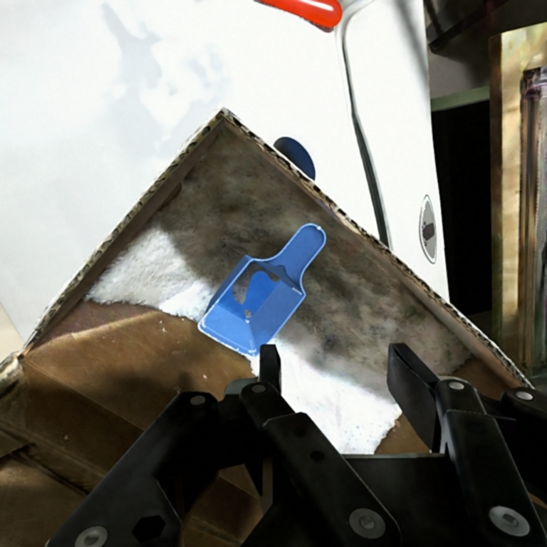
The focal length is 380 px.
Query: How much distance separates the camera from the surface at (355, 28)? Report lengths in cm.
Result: ~38.9 centimetres
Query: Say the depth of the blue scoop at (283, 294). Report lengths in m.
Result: ~0.348 metres
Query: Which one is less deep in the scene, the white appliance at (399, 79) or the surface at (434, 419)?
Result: the surface at (434, 419)
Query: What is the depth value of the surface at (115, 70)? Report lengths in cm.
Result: ~36.4 centimetres
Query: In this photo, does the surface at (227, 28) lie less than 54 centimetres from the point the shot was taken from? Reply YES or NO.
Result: YES
